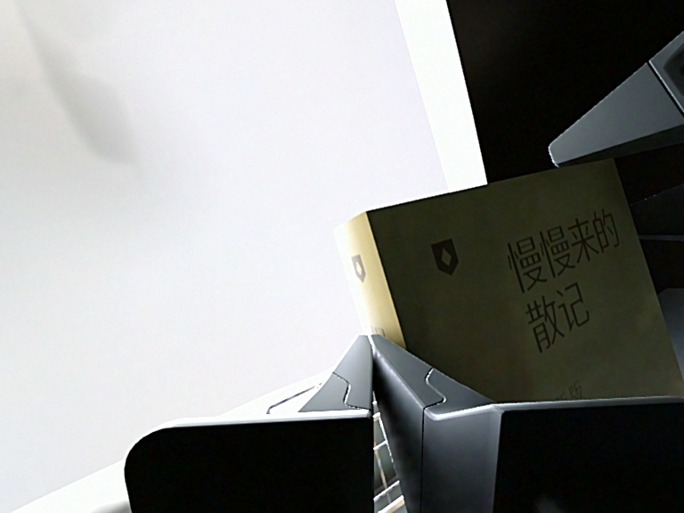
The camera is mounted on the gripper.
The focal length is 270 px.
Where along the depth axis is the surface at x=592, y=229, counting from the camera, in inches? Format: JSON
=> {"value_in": 5}
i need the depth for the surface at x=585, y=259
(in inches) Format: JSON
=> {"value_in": 5}
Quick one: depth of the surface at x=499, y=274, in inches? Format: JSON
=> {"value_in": 4}
